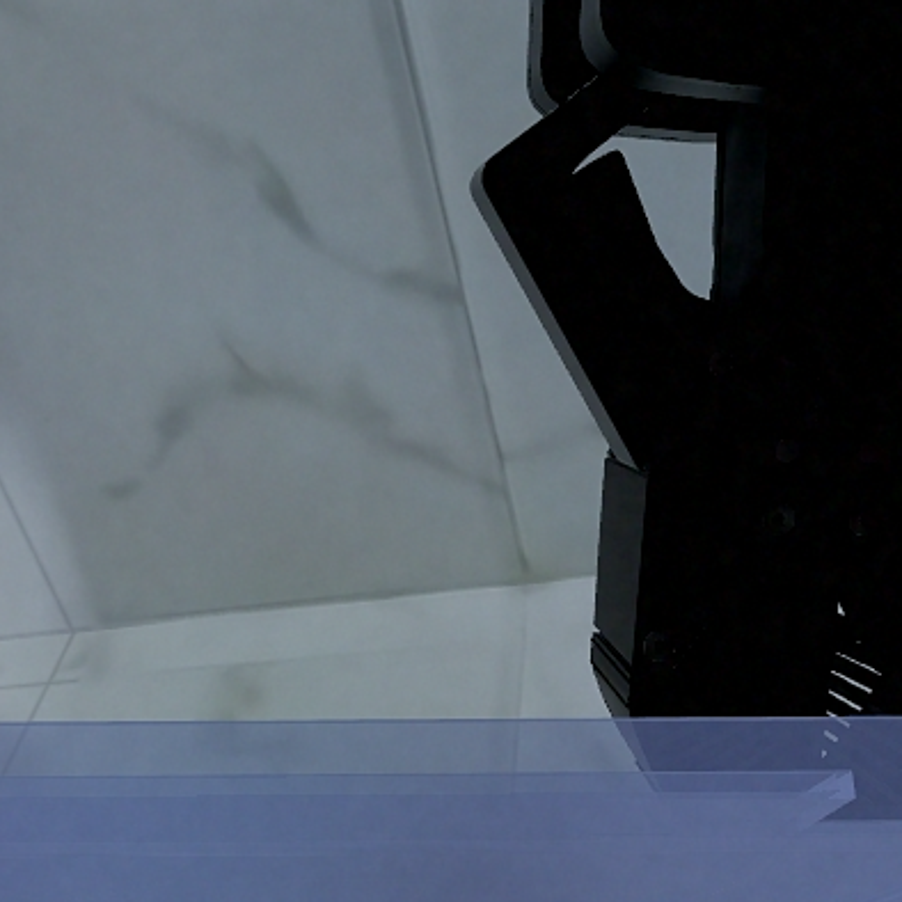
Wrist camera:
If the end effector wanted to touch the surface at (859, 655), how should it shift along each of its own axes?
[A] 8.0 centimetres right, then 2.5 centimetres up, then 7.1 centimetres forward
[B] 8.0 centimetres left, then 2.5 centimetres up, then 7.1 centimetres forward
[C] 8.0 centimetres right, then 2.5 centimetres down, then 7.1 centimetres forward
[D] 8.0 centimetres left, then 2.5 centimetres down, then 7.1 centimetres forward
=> C
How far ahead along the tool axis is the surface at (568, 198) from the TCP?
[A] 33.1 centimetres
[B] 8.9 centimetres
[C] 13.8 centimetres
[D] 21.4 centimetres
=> B
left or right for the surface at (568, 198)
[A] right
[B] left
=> A
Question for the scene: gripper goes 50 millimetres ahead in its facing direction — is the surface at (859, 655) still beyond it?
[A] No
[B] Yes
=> B
